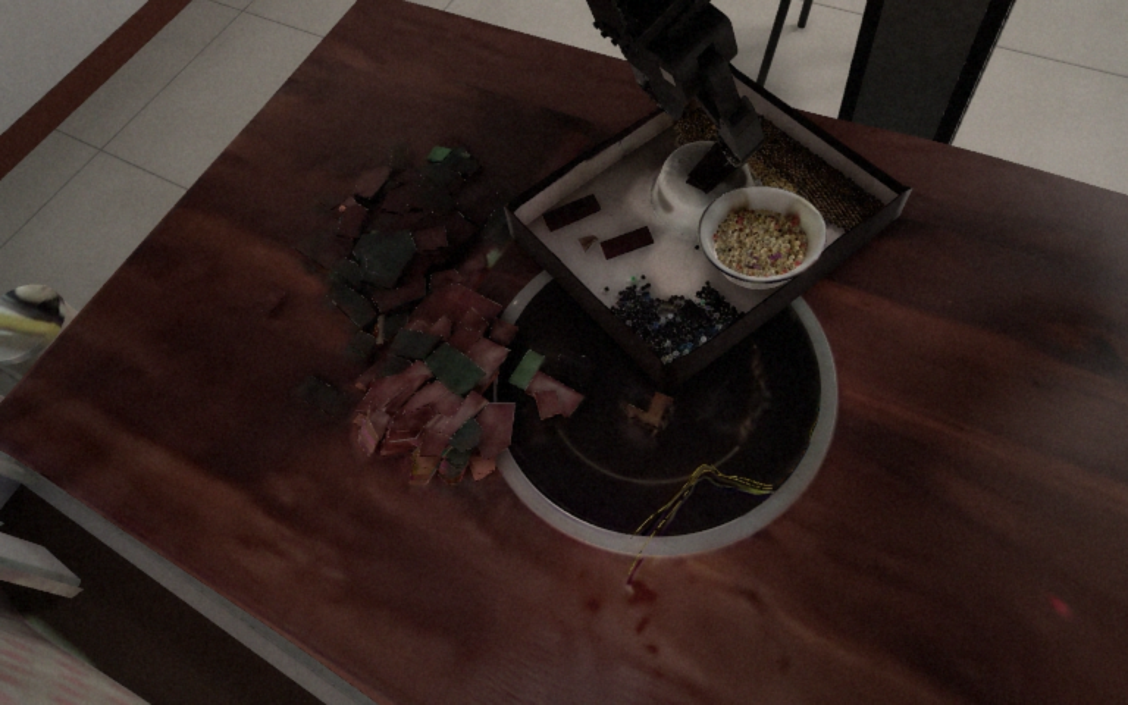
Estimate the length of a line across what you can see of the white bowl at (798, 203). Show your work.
Physical size ≈ 11.4 cm
Edge pixels: (707, 261), (816, 207)
Size in the image = √((816 − 707)² + (261 − 207)²) = 122 px
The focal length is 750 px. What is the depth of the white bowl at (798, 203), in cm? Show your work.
Distance = focal length × physical size / size in the image = 750 × 11.4 / 122 = 70.1 cm
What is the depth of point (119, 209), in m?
1.926
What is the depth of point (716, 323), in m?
0.689
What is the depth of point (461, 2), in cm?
213.8
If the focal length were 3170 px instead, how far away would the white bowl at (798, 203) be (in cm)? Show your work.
Distance = focal length × physical size / size in the image = 3170 × 11.4 / 122 = 296.2 cm
